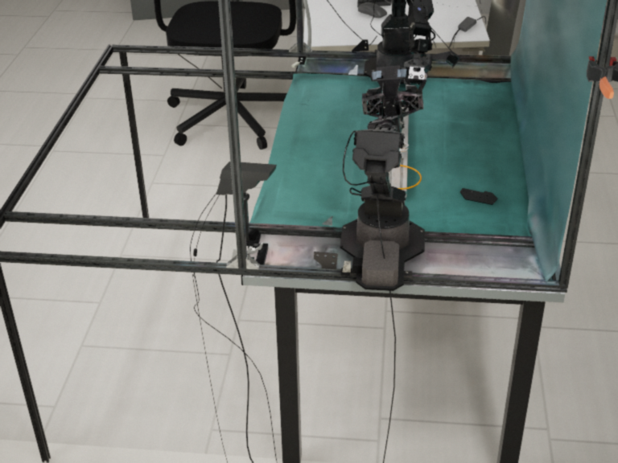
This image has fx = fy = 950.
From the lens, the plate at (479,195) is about 2.52 m away.
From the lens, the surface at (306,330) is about 3.20 m away.
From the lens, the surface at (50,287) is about 3.41 m away.
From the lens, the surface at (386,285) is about 2.17 m away.
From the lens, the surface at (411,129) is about 2.82 m away.
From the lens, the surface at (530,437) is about 2.80 m away.
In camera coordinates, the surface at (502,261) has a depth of 2.30 m.
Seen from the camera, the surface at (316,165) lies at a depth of 2.66 m.
